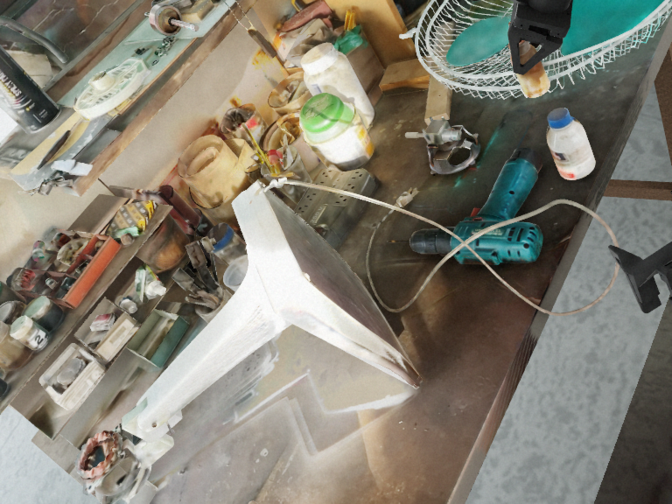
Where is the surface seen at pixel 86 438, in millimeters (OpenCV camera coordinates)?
(-391, 292, 975)

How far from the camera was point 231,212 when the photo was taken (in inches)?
45.64

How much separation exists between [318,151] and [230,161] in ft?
0.544

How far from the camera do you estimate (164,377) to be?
78.2 cm

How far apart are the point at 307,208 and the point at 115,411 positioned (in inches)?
17.80

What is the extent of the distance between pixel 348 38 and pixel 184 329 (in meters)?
0.634

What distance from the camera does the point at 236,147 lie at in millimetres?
1227

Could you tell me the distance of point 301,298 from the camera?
625mm

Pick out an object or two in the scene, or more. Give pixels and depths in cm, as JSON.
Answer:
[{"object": "beige power cord", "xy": [404, 196], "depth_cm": 99.7}, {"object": "white fan stand", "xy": [291, 288], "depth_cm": 62.2}]

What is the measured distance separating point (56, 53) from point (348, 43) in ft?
1.719

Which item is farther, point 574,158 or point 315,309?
point 574,158

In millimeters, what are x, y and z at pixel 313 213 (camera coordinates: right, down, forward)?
(-38, -66, 1058)

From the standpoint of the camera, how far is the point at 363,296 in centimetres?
81.0

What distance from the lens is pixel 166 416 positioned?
2.569 feet

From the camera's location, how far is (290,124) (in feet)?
4.060

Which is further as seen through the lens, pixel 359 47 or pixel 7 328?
pixel 359 47

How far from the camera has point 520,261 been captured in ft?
2.611

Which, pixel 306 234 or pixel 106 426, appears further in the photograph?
pixel 106 426
